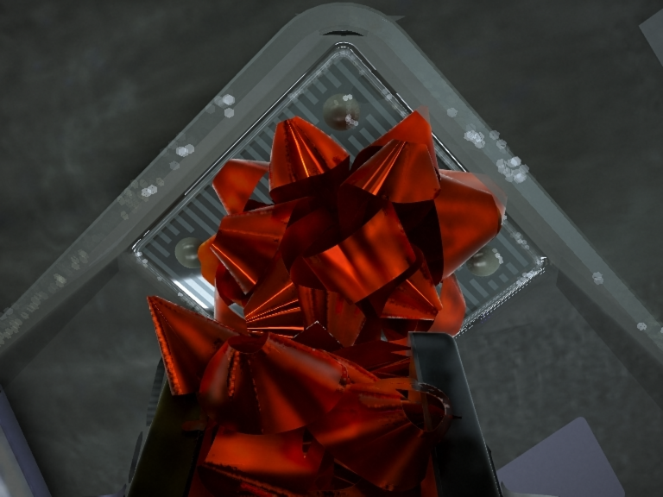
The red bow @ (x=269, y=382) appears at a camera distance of 0.071 metres.
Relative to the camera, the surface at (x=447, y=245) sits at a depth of 0.142 metres.
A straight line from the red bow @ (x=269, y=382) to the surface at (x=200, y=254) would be 0.097 metres long.
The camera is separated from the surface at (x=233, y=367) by 0.071 metres.
